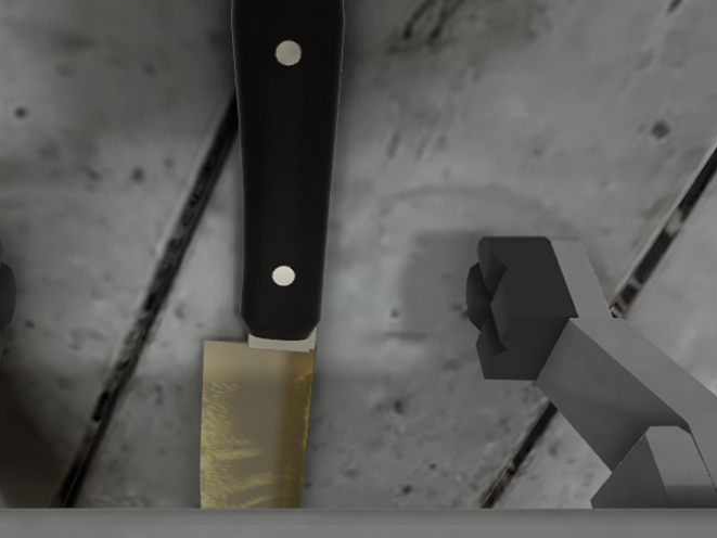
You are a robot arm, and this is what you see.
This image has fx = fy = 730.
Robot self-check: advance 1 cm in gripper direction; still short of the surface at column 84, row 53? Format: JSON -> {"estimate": true}
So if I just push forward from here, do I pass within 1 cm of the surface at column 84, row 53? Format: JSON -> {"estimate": false}
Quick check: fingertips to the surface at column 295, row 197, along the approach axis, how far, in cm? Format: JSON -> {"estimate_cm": 0.8}
